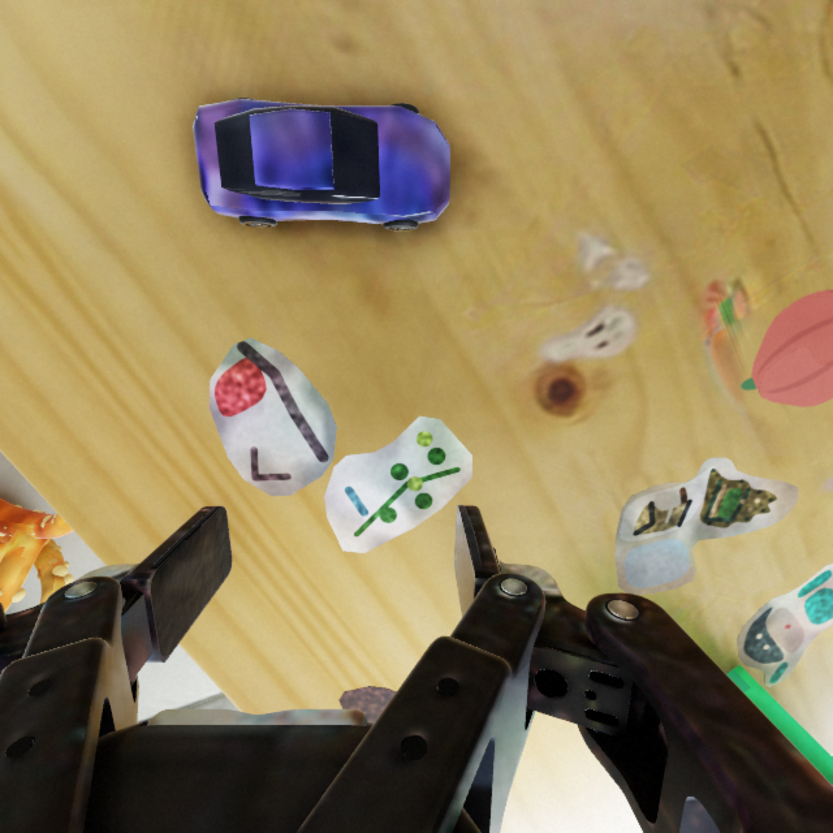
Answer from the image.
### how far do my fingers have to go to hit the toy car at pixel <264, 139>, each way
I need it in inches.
0.8 in left; 4.4 in up; 0.4 in forward

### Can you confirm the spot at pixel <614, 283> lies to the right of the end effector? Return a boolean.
true

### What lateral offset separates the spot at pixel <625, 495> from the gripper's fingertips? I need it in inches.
4.2 in right

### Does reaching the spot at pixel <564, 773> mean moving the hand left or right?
right

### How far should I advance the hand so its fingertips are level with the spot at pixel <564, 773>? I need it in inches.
about 1.5 in

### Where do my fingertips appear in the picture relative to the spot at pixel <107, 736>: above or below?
above

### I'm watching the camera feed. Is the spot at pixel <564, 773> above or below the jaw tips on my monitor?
below

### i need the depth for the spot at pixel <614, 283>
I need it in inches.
about 5.9 in

